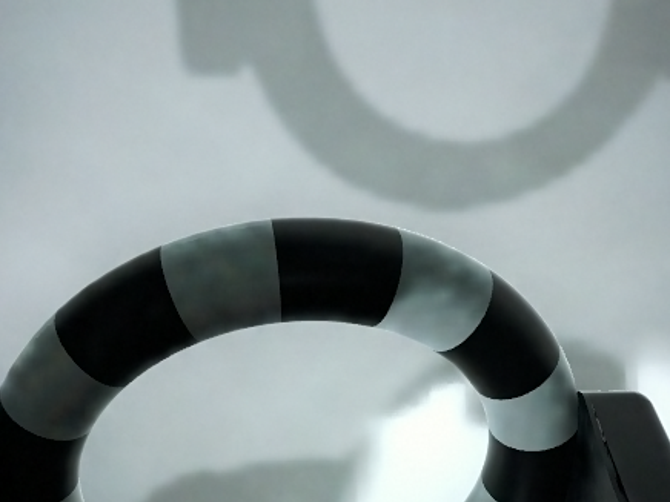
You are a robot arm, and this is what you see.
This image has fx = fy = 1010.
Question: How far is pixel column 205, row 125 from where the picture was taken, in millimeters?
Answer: 144 mm

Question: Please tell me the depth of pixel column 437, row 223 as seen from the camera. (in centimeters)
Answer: 15.3 cm

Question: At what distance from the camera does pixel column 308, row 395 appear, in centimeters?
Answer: 16.8 cm

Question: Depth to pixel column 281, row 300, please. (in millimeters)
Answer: 85 mm

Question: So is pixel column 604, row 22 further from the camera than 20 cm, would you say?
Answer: No

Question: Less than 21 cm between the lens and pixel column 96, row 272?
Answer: Yes

